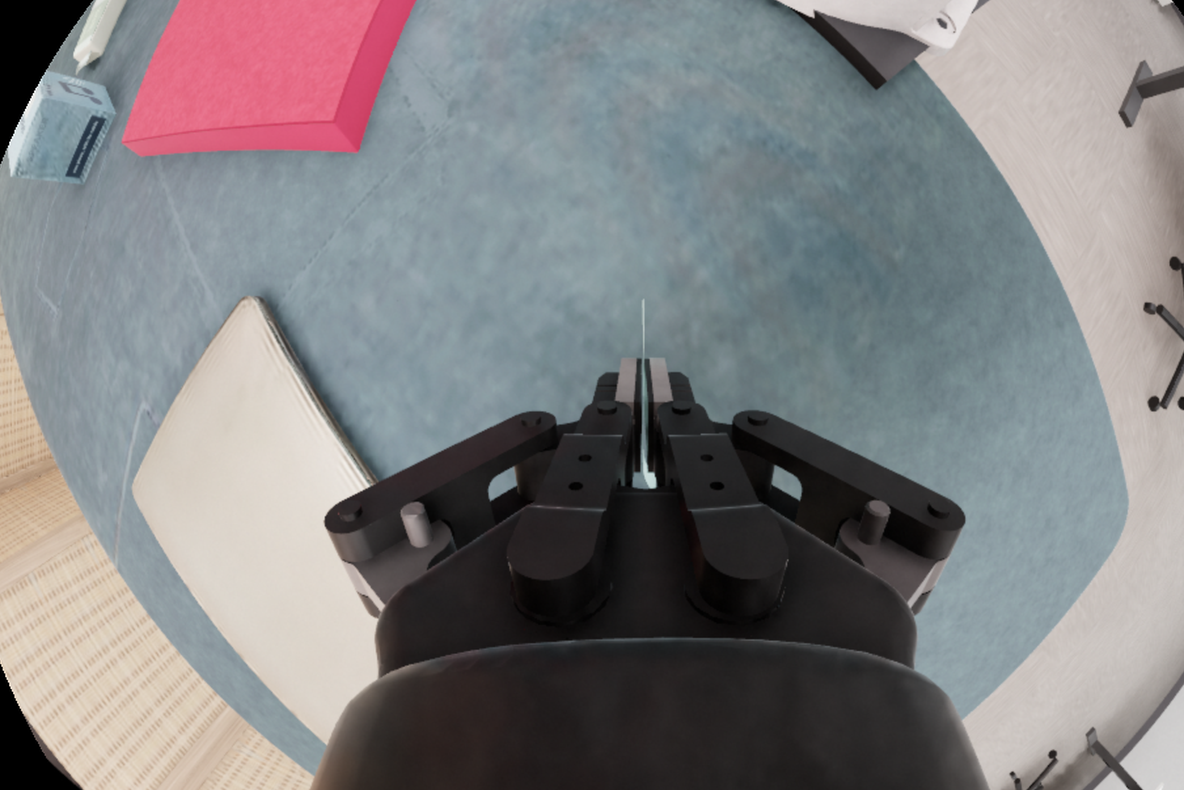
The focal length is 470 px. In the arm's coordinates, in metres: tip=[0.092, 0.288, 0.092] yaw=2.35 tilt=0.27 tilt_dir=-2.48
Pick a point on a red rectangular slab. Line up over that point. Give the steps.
Red rectangular slab: pixel (274, 76)
Spot straight below the gripper: (638, 374)
Offset right in the image ≈ -0.187 m
Offset up in the image ≈ 0.166 m
Image right, in the arm's axes = (cos(yaw), sin(yaw)) = (cos(2.35), sin(2.35)) = (-0.703, 0.711)
Image up, in the arm's axes = (-sin(yaw), cos(yaw)) = (-0.711, -0.703)
Move = offset right × image right + offset up × image up = -0.187 × (-0.703, 0.711) + 0.166 × (-0.711, -0.703) = (0.013, -0.250) m
New position = tip + move = (0.092, 0.288) + (0.013, -0.250) = (0.105, 0.038) m
Length of the move = √(0.013² + (-0.250)²) = 0.250 m
Lined up before moving (within 0.02 m)? 0.250 ≥ 0.02, so no
